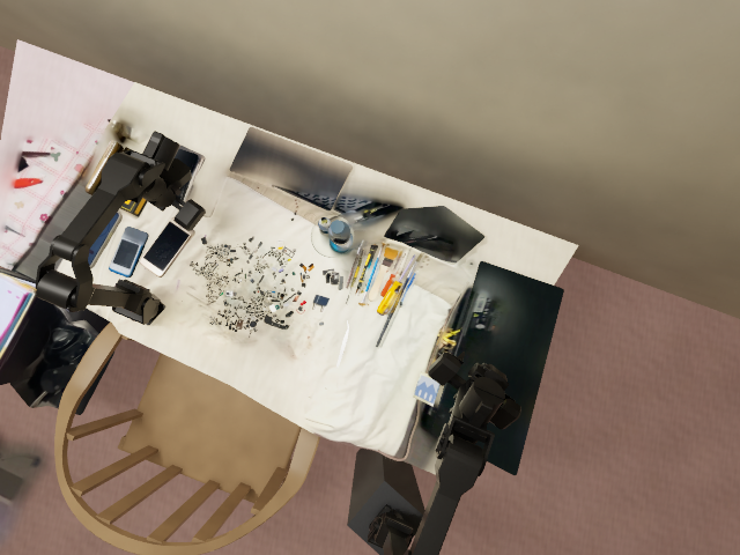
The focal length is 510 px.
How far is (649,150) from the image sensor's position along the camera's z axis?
42.22 inches

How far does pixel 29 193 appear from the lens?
52.23 inches

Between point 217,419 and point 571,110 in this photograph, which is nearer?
point 571,110

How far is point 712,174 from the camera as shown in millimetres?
1068

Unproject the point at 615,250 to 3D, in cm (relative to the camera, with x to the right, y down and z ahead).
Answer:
(85.9, -9.5, 176.8)

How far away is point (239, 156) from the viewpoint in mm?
1316

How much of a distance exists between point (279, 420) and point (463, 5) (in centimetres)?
122.0

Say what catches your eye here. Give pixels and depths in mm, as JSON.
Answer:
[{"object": "tan chair", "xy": [260, 446], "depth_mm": 1546}, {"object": "black angular sheet", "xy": [435, 222], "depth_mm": 1274}, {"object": "large yellow screwdriver", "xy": [386, 304], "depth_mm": 1265}, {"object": "blue white phone", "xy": [132, 242], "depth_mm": 1298}, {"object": "pink patterned cloth", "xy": [75, 94], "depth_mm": 1354}, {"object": "dark rectangular panel", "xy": [258, 160], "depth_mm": 1314}]

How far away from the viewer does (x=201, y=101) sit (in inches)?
73.42

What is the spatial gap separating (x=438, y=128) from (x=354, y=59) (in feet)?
1.010

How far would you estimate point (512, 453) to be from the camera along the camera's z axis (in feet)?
4.076

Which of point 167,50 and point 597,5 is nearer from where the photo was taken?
point 597,5

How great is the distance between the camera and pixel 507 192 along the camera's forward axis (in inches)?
63.62

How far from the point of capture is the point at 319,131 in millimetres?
1709

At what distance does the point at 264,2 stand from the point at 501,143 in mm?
651

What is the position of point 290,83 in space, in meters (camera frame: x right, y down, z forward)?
(-0.222, -0.544, 1.420)

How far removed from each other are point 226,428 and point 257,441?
0.341ft
